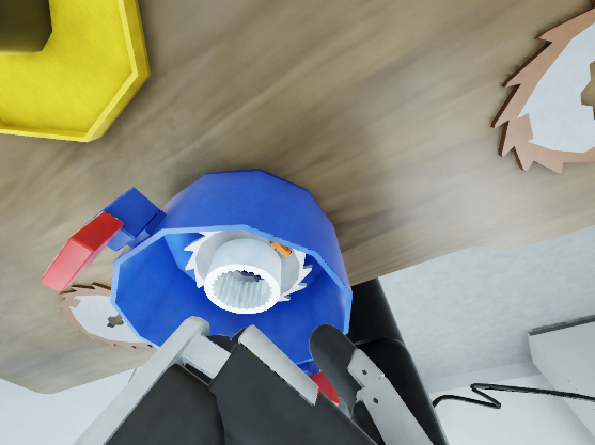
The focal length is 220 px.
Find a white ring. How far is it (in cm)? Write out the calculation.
Location: (224, 297)
Edges: (206, 276), (280, 276)
Apparent size = 280 - 206 = 74 px
Actual size ≈ 6.4 cm
Distance from the camera = focal length × actual size / apparent size = 220 × 6.4 / 74 = 19.0 cm
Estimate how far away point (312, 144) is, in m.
0.186
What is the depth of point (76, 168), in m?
0.203
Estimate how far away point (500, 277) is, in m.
1.338
